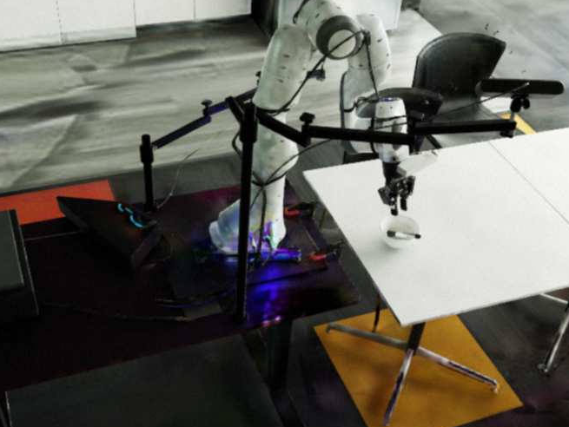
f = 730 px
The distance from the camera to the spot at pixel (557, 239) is 7.9 feet.
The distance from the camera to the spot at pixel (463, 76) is 11.4 feet.
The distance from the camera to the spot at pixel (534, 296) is 10.3 feet.
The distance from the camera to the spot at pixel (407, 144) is 5.1 feet.
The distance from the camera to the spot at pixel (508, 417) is 8.9 feet.
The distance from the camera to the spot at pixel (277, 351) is 8.2 feet.
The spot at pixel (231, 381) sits 9.0 feet from the camera.
